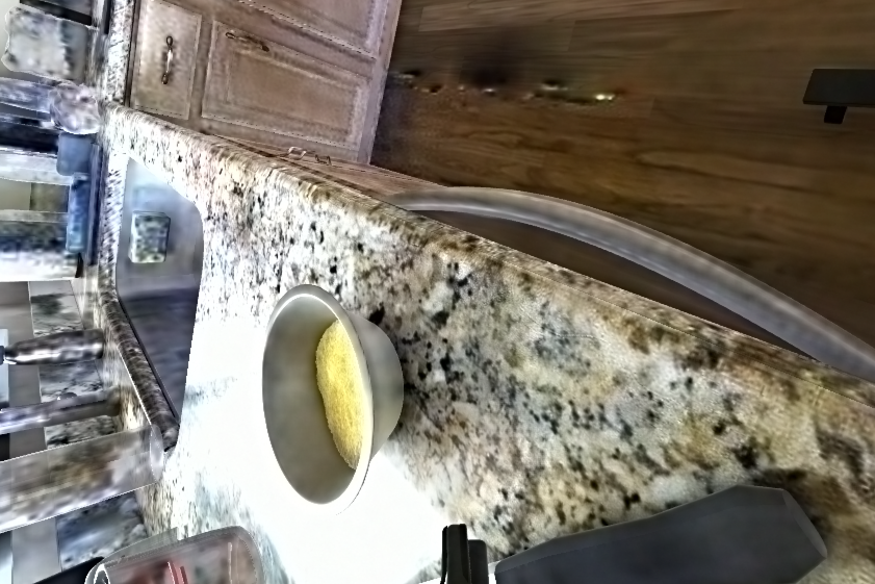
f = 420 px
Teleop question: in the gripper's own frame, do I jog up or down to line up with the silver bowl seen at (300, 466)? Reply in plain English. In the gripper's own frame, pointing straight at the silver bowl seen at (300, 466) requires the gripper to move down.
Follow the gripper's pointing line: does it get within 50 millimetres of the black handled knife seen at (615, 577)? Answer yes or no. No.
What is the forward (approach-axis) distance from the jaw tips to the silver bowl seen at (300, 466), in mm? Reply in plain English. For the fingertips to be even with the silver bowl seen at (300, 466), the arm must advance 152 millimetres.
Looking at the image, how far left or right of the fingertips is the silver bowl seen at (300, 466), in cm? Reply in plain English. Centering the tool tip on the silver bowl seen at (300, 466) calls for a sideways translation of 10.5 centimetres to the left.
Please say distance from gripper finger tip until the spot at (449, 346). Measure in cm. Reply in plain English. Measured at the fingertips, my distance to the spot at (449, 346) is 12.3 centimetres.
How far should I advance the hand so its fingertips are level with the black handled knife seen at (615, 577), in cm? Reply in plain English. The fingertips would come level with the black handled knife seen at (615, 577) after a forward move of 3.3 centimetres.
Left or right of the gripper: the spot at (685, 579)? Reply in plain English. In this image, the spot at (685, 579) sits on the gripper's right.
